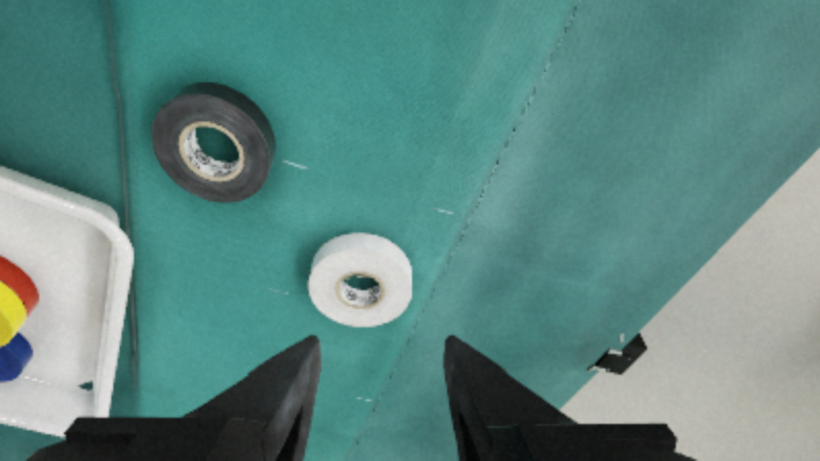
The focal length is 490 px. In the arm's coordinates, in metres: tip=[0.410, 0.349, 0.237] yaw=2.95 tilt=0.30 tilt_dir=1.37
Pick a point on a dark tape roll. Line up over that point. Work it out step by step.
Dark tape roll: at (252, 155)
Spot straight below the gripper: (390, 111)
Error right in the image: about -0.081 m
Error up in the image: about -0.018 m
Image right, in the arm's axes = (cos(yaw), sin(yaw)) = (cos(2.95), sin(2.95)) = (-0.982, 0.190)
Image up, in the arm's axes = (-sin(yaw), cos(yaw)) = (-0.190, -0.982)
Move = error right * image right + error up * image up = -0.081 * (-0.982, 0.190) + (-0.018) * (-0.190, -0.982) = (0.083, 0.002) m
Goal = tip + move = (0.410, 0.349) + (0.083, 0.002) = (0.493, 0.351) m
Distance to move = sqrt(0.083^2 + 0.002^2) = 0.083 m
Lined up before moving (within 0.02 m)? 0.083 >= 0.02, so no
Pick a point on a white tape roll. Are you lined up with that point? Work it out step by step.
White tape roll: at (392, 301)
Spot straight below the gripper: (390, 111)
Error right in the image: about 0.000 m
Error up in the image: about -0.135 m
Image right, in the arm's axes = (cos(yaw), sin(yaw)) = (cos(2.95), sin(2.95)) = (-0.982, 0.190)
Image up, in the arm's axes = (-sin(yaw), cos(yaw)) = (-0.190, -0.982)
Move = error right * image right + error up * image up = 0.000 * (-0.982, 0.190) + (-0.135) * (-0.190, -0.982) = (0.026, 0.133) m
Goal = tip + move = (0.410, 0.349) + (0.026, 0.133) = (0.436, 0.482) m
Distance to move = sqrt(0.026^2 + 0.133^2) = 0.136 m
Lined up (within 0.02 m)? 0.136 >= 0.02, so no
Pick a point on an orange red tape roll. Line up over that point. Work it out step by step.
Orange red tape roll: at (1, 268)
Spot straight below the gripper: (390, 111)
Error right in the image: about -0.297 m
Error up in the image: about -0.118 m
Image right, in the arm's axes = (cos(yaw), sin(yaw)) = (cos(2.95), sin(2.95)) = (-0.982, 0.190)
Image up, in the arm's axes = (-sin(yaw), cos(yaw)) = (-0.190, -0.982)
Move = error right * image right + error up * image up = -0.297 * (-0.982, 0.190) + (-0.118) * (-0.190, -0.982) = (0.314, 0.059) m
Goal = tip + move = (0.410, 0.349) + (0.314, 0.059) = (0.724, 0.408) m
Distance to move = sqrt(0.314^2 + 0.059^2) = 0.319 m
Lined up before moving (within 0.02 m)? 0.319 >= 0.02, so no
